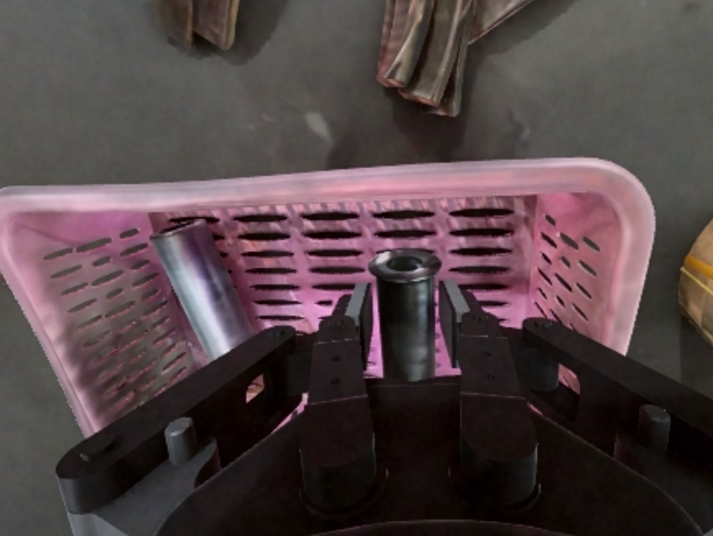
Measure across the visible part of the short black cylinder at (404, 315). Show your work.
Actual size ≈ 2.5 cm
Endpoints: (377, 315), (435, 315)
Size in the image = 435 - 377 = 58 px
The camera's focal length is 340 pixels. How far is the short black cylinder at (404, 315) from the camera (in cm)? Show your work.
Distance = focal length × actual size / size in the image = 340 × 2.5 / 58 = 14.7 cm
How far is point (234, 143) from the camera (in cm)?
19.9
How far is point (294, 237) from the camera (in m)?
0.21
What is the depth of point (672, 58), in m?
0.16
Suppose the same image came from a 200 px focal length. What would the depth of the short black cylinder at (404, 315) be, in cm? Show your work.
Distance = focal length × actual size / size in the image = 200 × 2.5 / 58 = 8.6 cm
